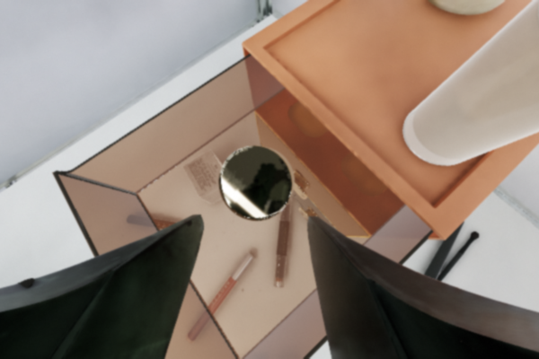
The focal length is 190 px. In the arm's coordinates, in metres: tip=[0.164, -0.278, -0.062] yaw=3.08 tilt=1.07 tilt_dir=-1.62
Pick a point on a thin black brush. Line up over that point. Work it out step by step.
Thin black brush: at (463, 249)
Spot straight below the gripper: (259, 218)
Error right in the picture ≈ 0.292 m
Error up in the picture ≈ -0.033 m
Picture right, in the arm's axes = (cos(yaw), sin(yaw)) = (cos(3.08), sin(3.08)) = (-0.998, 0.062)
Picture up, in the arm's axes = (-sin(yaw), cos(yaw)) = (-0.062, -0.998)
Move = error right × picture right + error up × picture up = 0.292 × (-0.998, 0.062) + (-0.033) × (-0.062, -0.998) = (-0.289, 0.051) m
Goal = tip + move = (0.164, -0.278) + (-0.289, 0.051) = (-0.125, -0.227) m
Distance to move = √((-0.289)² + 0.051²) = 0.293 m
Lined up to begin with (within 0.02 m)? 0.293 ≥ 0.02, so no
